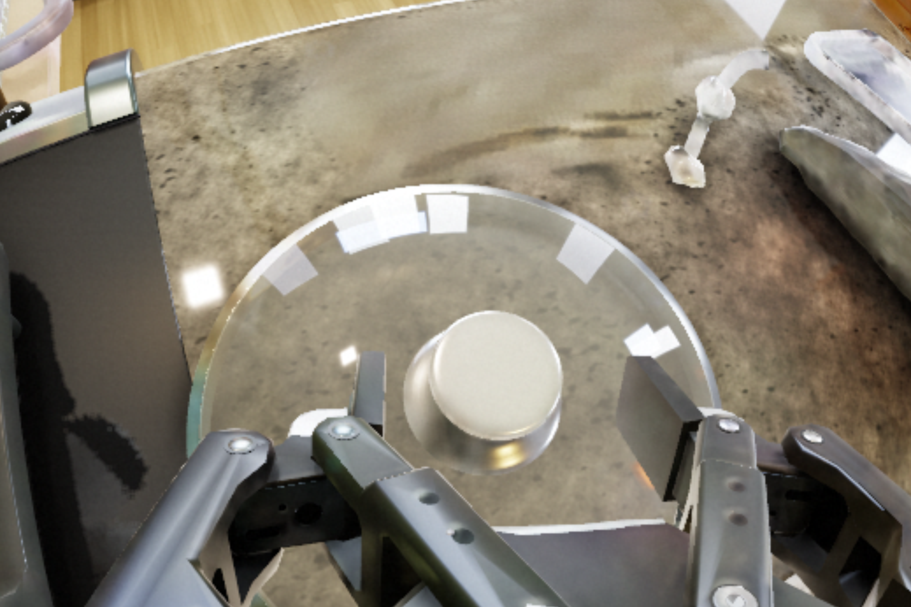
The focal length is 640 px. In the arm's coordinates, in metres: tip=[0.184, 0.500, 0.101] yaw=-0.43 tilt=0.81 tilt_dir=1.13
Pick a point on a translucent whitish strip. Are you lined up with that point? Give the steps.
Translucent whitish strip: pixel (720, 102)
Where the gripper would land, going straight down: (498, 384)
Gap right in the picture ≈ 0.132 m
Gap up in the picture ≈ 0.158 m
Picture right, in the arm's axes = (cos(yaw), sin(yaw)) = (cos(-0.43), sin(-0.43)) = (0.909, -0.417)
Picture up, in the arm's axes = (-sin(yaw), cos(yaw)) = (0.417, 0.909)
Move = gap right × picture right + gap up × picture up = 0.132 × (0.909, -0.417) + 0.158 × (0.417, 0.909) = (0.186, 0.089) m
Goal = tip + move = (0.184, 0.500) + (0.186, 0.089) = (0.370, 0.589) m
Length of the move = √(0.186² + 0.089²) = 0.206 m
Lined up (within 0.02 m)? 0.206 ≥ 0.02, so no
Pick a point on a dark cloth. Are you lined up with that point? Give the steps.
Dark cloth: pixel (876, 202)
Where the gripper would land, going straight down: (498, 384)
Gap right in the picture ≈ 0.213 m
Gap up in the picture ≈ 0.106 m
Picture right, in the arm's axes = (cos(yaw), sin(yaw)) = (cos(-0.43), sin(-0.43)) = (0.909, -0.417)
Picture up, in the arm's axes = (-sin(yaw), cos(yaw)) = (0.417, 0.909)
Move = gap right × picture right + gap up × picture up = 0.213 × (0.909, -0.417) + 0.106 × (0.417, 0.909) = (0.238, 0.008) m
Goal = tip + move = (0.184, 0.500) + (0.238, 0.008) = (0.422, 0.508) m
Length of the move = √(0.238² + 0.008²) = 0.238 m
Lined up (within 0.02 m)? 0.238 ≥ 0.02, so no
